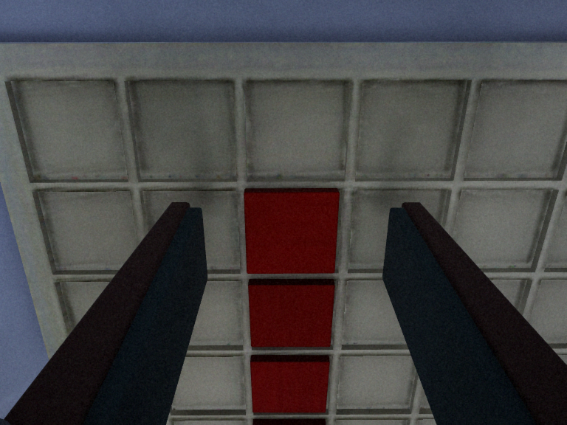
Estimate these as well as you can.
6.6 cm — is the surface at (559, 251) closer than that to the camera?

No.

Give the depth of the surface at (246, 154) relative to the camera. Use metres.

Around 0.119 m.

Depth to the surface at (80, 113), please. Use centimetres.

Around 11.5 cm.

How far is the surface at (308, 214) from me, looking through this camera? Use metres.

Around 0.121 m.

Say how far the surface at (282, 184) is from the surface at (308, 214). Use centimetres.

Around 1.1 cm.

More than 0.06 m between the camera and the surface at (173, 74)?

Yes.

